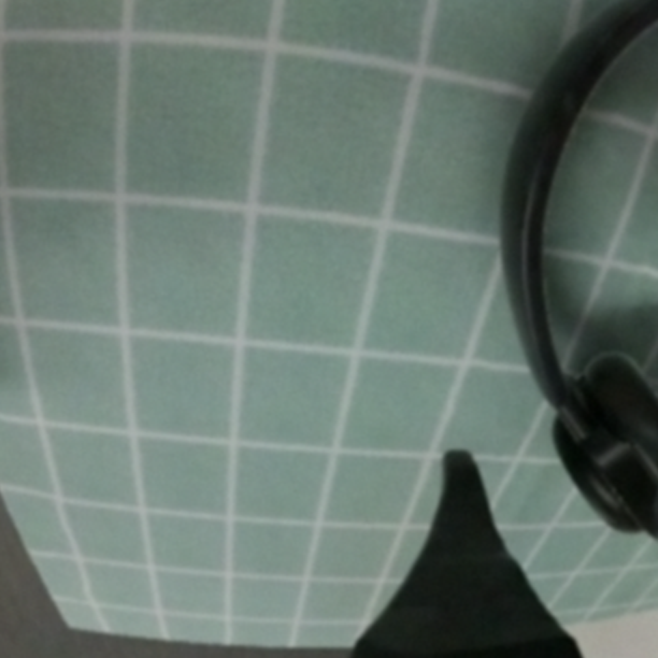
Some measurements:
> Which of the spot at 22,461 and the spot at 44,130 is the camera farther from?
The spot at 22,461.
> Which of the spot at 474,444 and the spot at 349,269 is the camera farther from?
The spot at 474,444.
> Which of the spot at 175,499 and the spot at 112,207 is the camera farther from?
The spot at 175,499.
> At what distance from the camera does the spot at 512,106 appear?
Approx. 15.1 cm.
